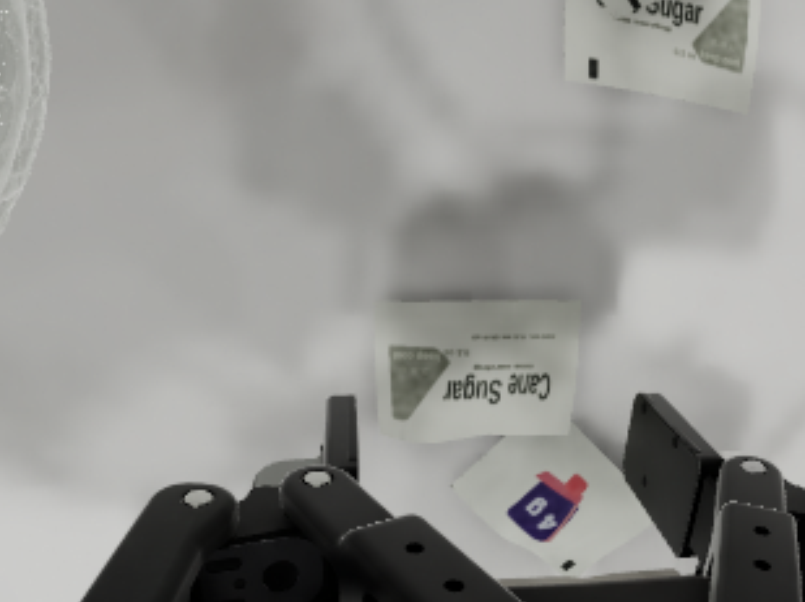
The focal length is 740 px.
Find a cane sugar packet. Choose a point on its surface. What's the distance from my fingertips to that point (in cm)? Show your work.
Where the fingertips would meet: at (493, 421), depth ≈ 16.9 cm
Cane sugar packet: at (504, 347), depth ≈ 19.0 cm
Ahead = object depth - fingertip depth = 19.0 - 16.9 = 2.1 cm
Right of the fingertips ≈ 0.7 cm
Down from the fingertips ≈ -1.8 cm
Straight-line distance = √(ahead² + right² + down²) = √(2.1² + 0.7² + (-1.8)²) = 2.9 cm
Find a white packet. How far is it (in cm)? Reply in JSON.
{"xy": [550, 488], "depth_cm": 20.1}
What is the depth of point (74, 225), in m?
0.185
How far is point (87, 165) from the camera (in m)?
0.179
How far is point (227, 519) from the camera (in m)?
0.109
